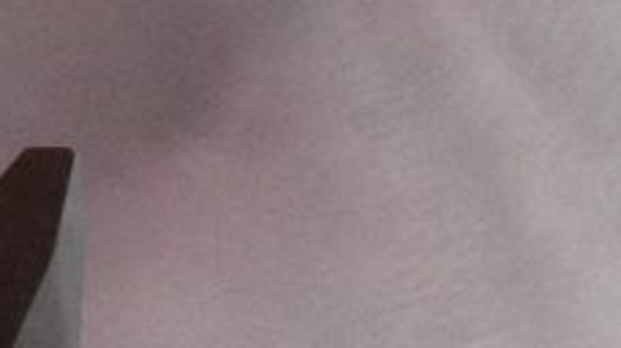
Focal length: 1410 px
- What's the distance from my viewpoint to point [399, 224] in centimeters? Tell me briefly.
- Estimated at 31.1 cm.
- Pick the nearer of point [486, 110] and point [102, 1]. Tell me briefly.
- Point [486, 110] sits closer.
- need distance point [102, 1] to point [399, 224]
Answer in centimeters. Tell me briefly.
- It comes to 11.5 cm.
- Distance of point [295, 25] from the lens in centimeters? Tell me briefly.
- Close to 37.1 cm.
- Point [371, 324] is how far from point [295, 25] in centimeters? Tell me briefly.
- Estimated: 10.9 cm.
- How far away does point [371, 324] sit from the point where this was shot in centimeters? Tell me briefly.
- 29.0 cm or so.
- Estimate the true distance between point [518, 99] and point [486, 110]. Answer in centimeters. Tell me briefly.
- Around 0.9 cm.
